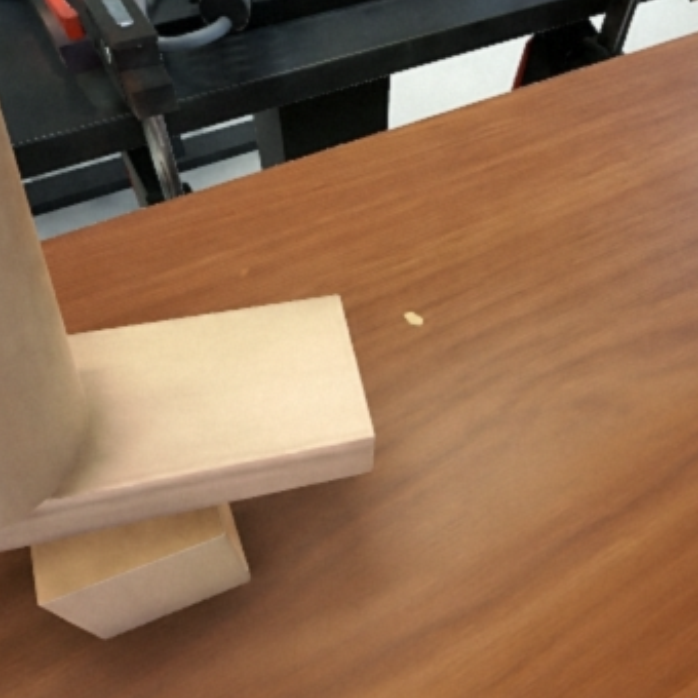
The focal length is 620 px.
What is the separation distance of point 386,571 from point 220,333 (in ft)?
0.197

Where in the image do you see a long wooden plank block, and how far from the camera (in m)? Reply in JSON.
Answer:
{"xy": [288, 376], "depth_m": 0.102}

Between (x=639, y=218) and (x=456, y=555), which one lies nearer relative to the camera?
(x=456, y=555)

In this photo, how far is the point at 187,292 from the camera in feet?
0.557

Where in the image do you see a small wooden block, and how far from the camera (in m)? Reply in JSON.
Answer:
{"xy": [194, 569], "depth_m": 0.109}

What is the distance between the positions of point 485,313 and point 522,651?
8.4cm

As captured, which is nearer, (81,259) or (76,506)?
(76,506)

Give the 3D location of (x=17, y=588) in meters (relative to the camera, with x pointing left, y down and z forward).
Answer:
(0.064, 0.047, 0.127)

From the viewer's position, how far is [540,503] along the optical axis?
135 millimetres

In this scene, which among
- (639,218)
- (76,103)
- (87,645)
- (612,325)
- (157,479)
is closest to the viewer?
(157,479)

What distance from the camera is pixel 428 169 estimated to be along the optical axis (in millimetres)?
199

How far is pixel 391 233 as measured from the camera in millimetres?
183

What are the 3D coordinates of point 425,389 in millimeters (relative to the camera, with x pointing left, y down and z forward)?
(-19, 10, 152)

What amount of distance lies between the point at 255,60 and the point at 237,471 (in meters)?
0.246

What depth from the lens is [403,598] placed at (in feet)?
0.406

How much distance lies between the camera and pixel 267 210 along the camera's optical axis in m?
0.188

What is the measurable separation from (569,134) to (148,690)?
200mm

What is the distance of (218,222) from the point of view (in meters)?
0.185

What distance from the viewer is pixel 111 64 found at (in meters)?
0.233
